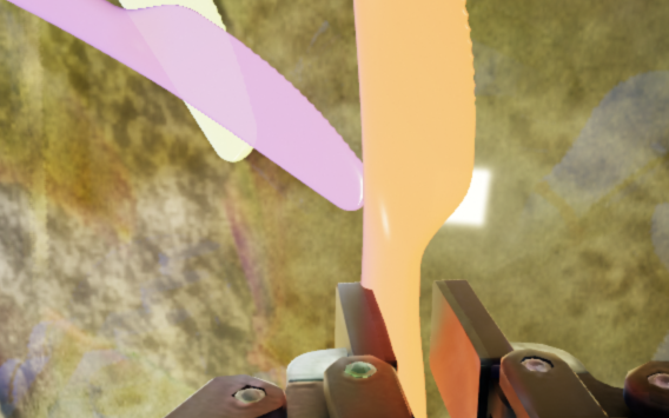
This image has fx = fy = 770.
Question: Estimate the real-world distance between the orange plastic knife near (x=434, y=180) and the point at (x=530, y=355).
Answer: 4.0 centimetres

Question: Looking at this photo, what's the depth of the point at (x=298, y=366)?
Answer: 13.8 centimetres

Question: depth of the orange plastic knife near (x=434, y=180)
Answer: 15.4 centimetres

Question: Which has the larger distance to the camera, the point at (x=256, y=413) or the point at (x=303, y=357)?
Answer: The point at (x=303, y=357)

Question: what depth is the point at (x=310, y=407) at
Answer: 12.5 centimetres

